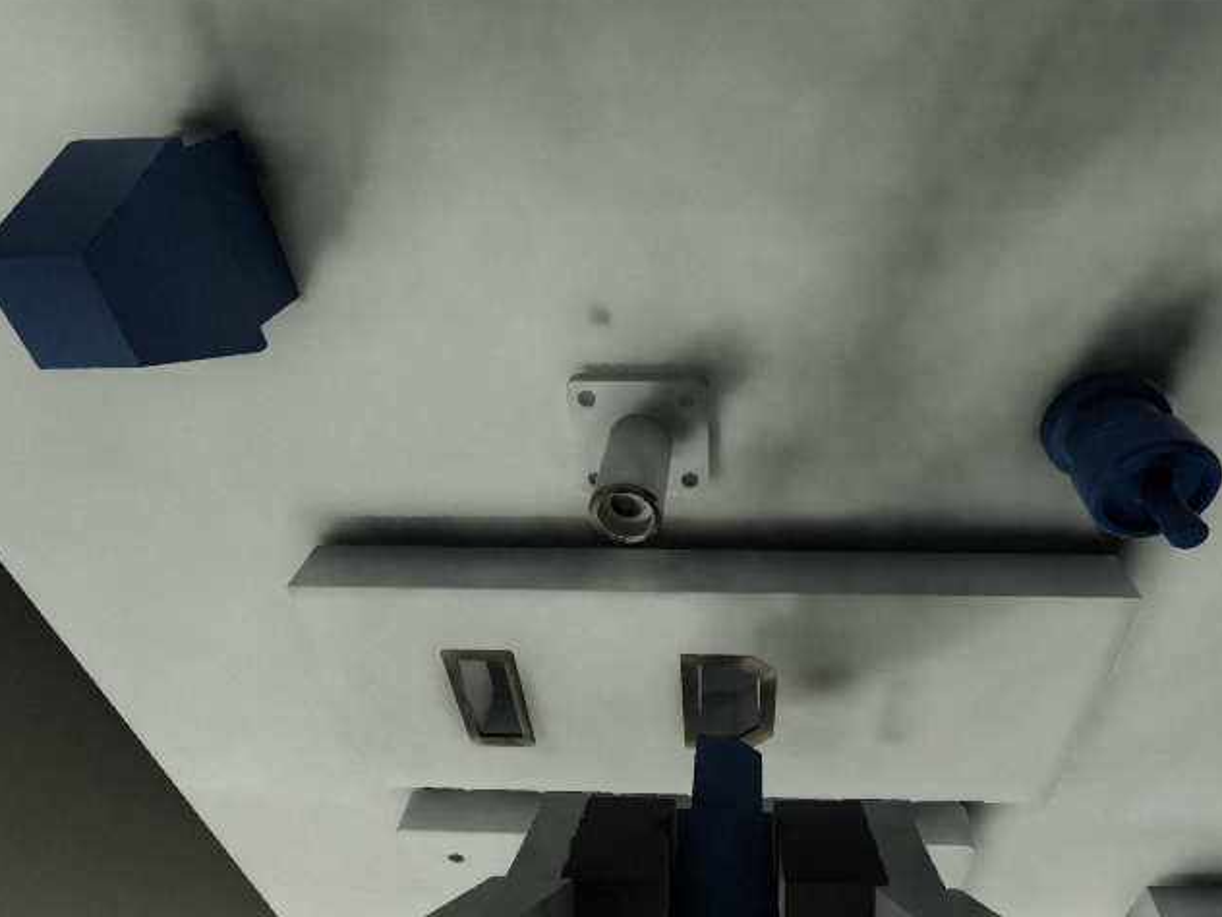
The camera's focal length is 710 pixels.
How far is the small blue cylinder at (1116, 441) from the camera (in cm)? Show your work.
True span ≈ 2.3 cm
Endpoints: (1069, 385), (1201, 543)
Apparent span = sqrt((1201 - 1069)^2 + (543 - 385)^2) = 206 px
Distance = focal length * true span / apparent span = 710 * 2.3 / 206 = 7.9 cm
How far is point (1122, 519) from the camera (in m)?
0.081
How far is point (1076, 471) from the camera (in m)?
0.081
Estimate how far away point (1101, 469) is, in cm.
7.6
